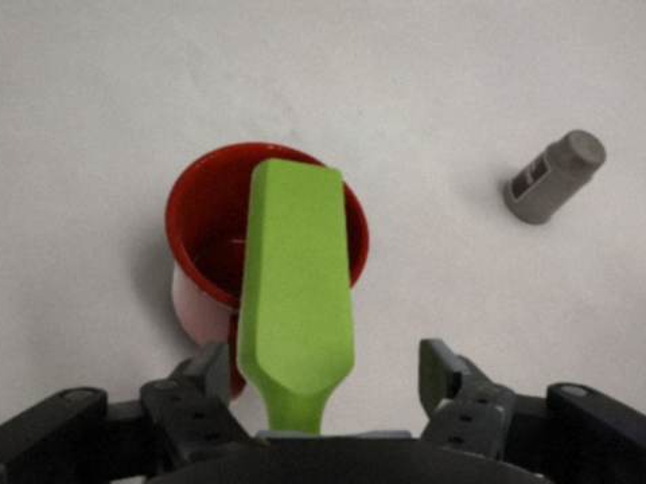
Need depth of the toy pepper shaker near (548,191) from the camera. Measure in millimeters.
366 millimeters.
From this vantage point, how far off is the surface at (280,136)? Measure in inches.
14.4 inches.
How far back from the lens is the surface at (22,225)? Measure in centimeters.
28.0 centimeters.
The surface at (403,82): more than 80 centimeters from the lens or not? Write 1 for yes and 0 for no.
0
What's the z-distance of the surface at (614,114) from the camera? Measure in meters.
0.506 meters.
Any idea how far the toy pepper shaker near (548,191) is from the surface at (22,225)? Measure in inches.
13.3 inches.
